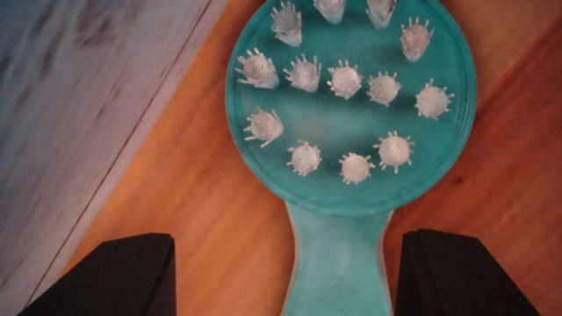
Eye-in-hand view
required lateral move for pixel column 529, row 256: right
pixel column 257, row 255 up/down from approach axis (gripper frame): down by 1.3 cm
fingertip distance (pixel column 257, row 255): 2.9 cm
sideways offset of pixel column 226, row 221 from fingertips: left by 1.5 cm
